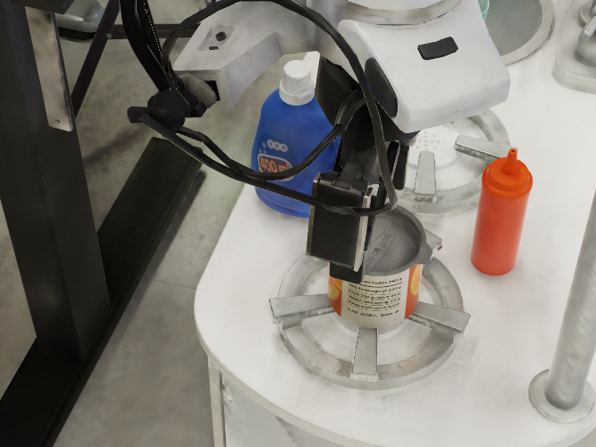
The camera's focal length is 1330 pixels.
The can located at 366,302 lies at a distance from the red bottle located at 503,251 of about 12.3 centimeters.
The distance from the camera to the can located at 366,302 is 87.7 centimeters.
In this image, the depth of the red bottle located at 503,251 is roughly 94.3 centimeters.
